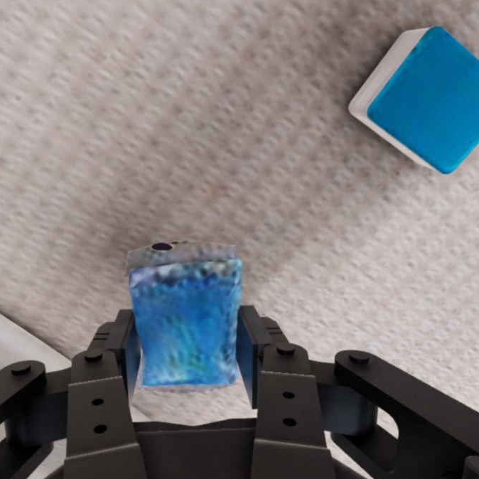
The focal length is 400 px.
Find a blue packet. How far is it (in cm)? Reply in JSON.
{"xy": [185, 343], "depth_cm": 14.6}
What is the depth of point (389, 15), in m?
0.145
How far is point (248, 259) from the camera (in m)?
0.187
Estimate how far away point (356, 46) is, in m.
0.150
